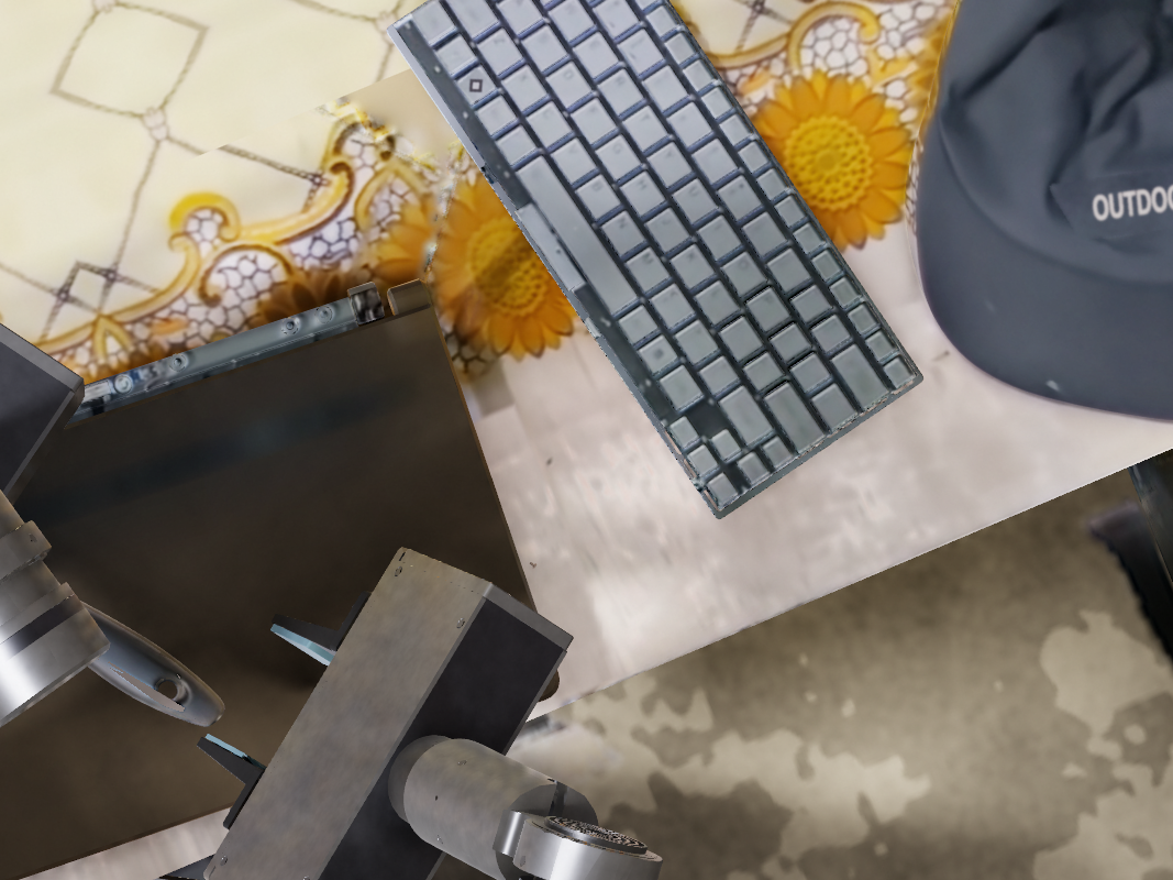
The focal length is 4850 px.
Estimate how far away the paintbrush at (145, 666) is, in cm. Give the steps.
Actual size ≈ 2.4 cm
Endpoints: (127, 695), (158, 646)
Apparent size = √((158 − 127)² + (695 − 646)²) = 58 px
Depth = focal length × actual size ÷ apparent size = 4850 × 2.4 ÷ 58 = 200.7 cm
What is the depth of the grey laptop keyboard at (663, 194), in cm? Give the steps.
Actual size ≈ 10.7 cm
Endpoints: (552, 269), (755, 133)
Apparent size = √((755 − 552)² + (269 − 133)²) = 244 px
Depth = focal length × actual size ÷ apparent size = 4850 × 10.7 ÷ 244 = 212.7 cm
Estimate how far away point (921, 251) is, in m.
2.121
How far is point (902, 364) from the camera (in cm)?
212.0
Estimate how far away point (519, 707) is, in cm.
184.8
